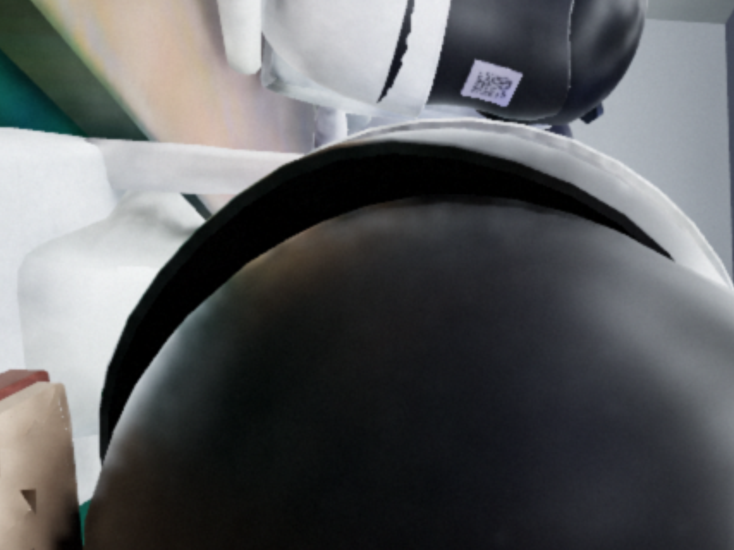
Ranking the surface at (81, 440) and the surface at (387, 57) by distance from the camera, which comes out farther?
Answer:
The surface at (387, 57)
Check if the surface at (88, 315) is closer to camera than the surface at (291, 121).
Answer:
Yep
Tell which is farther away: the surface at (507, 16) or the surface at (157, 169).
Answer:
The surface at (507, 16)
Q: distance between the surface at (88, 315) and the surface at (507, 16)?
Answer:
Around 16.9 centimetres
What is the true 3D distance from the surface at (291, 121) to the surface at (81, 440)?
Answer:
Around 25.5 centimetres
